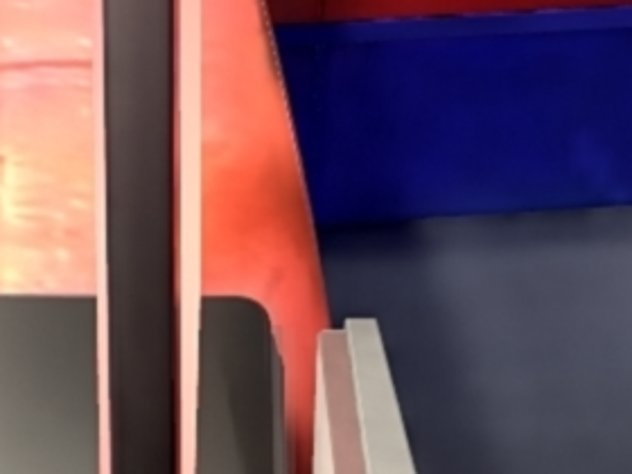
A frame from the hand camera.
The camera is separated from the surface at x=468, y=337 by 1.51 m.
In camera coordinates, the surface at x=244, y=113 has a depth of 0.60 m.
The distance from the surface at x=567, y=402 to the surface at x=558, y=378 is 0.03 m.
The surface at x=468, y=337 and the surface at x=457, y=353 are 0.02 m apart.
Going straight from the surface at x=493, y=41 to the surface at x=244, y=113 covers 0.87 m.
